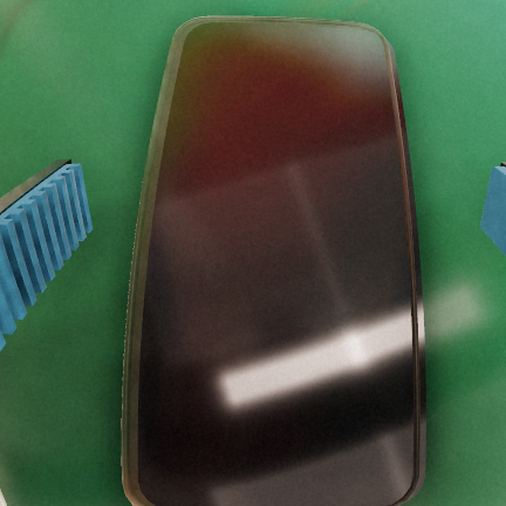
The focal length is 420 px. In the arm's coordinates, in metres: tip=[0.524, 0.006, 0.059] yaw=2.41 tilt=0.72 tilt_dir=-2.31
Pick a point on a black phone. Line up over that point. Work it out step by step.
Black phone: at (321, 244)
Where the gripper would land: (285, 226)
Error right in the image ≈ 0.010 m
Error up in the image ≈ -0.005 m
Image right, in the arm's axes = (cos(yaw), sin(yaw)) = (cos(2.41), sin(2.41)) = (-0.744, 0.668)
Image up, in the arm's axes = (-sin(yaw), cos(yaw)) = (-0.668, -0.744)
Move = error right · image right + error up · image up = 0.010 · (-0.744, 0.668) + (-0.005) · (-0.668, -0.744) = (-0.004, 0.010) m
Goal = tip + move = (0.524, 0.006) + (-0.004, 0.010) = (0.520, 0.016) m
Length of the move = √((-0.004)² + 0.010²) = 0.011 m
Lined up to begin with (within 0.02 m)? 0.011 < 0.02, so yes
